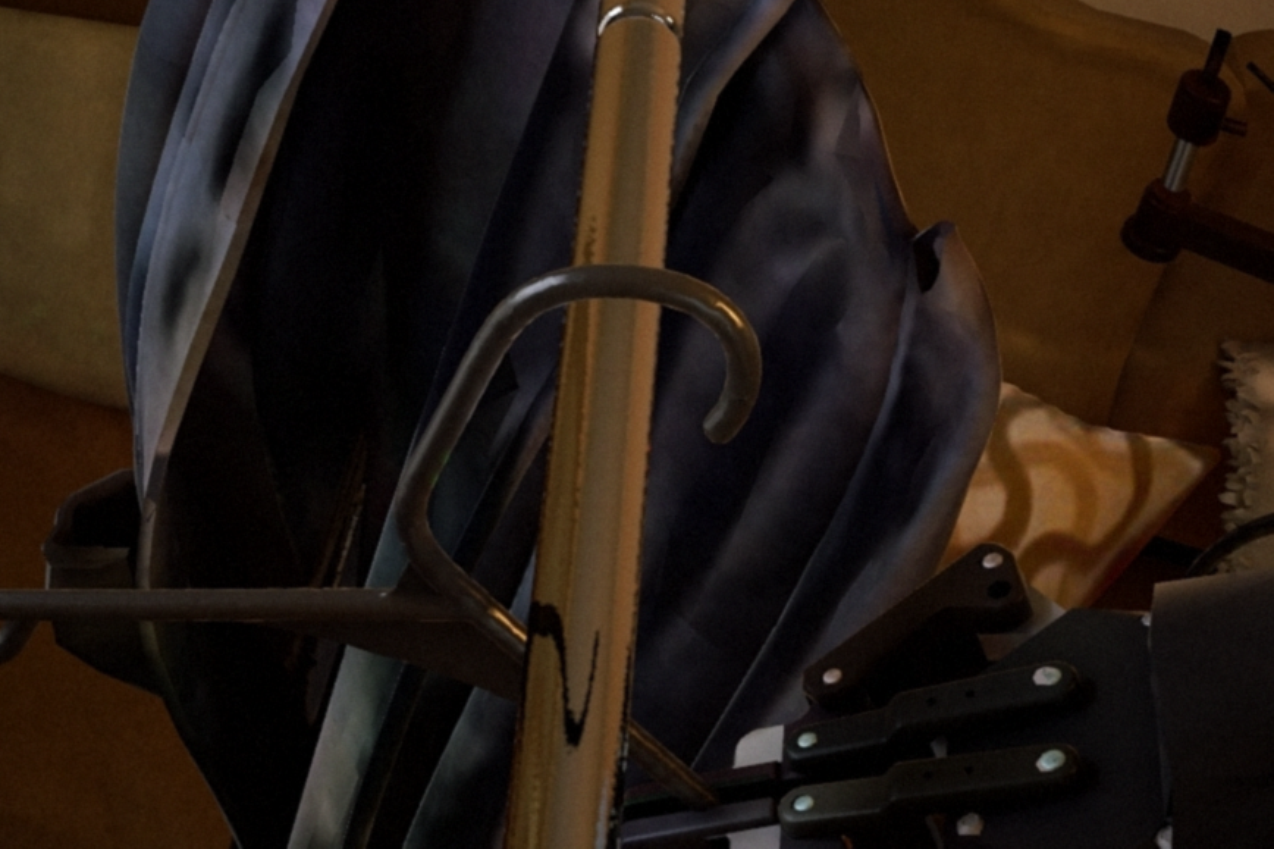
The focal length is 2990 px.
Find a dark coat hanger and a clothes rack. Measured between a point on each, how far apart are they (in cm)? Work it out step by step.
Dark coat hanger: at (455, 607), depth ≈ 64.2 cm
Clothes rack: at (596, 495), depth ≈ 62.8 cm
Difference in the image plane ≈ 3.9 cm
Depth difference = 64.2 - 62.8 = 1.4 cm
Straight-line distance = √(difference in the image plane² + depth difference²) = √(3.9² + 1.4²) = 4.1 cm
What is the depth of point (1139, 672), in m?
0.66
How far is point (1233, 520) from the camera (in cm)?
224.0
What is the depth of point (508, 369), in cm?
110.2
